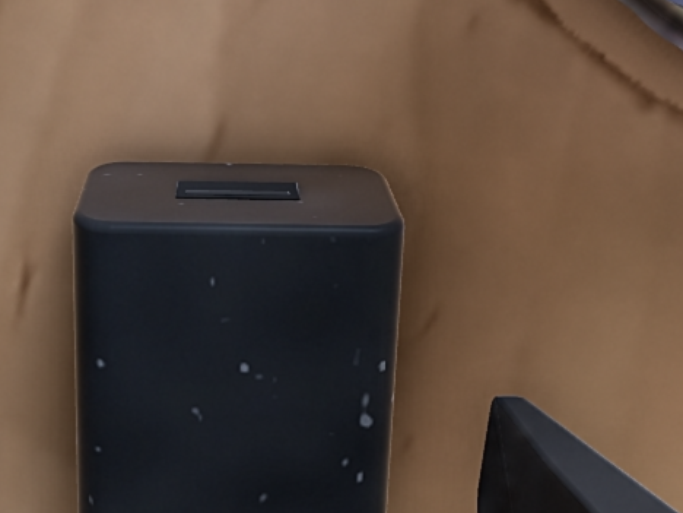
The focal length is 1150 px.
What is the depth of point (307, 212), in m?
0.112
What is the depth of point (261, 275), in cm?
11.0
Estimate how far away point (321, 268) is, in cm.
10.9
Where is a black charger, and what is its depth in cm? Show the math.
Position in the image: (244, 458)
Opposite edges: (75, 416), (392, 421)
Apparent span = sqrt((392 - 75)**2 + (421 - 416)**2) = 317 px
True span ~ 3.2 cm
Distance from the camera = focal length * true span / apparent span = 1150 * 3.2 / 317 = 11.6 cm
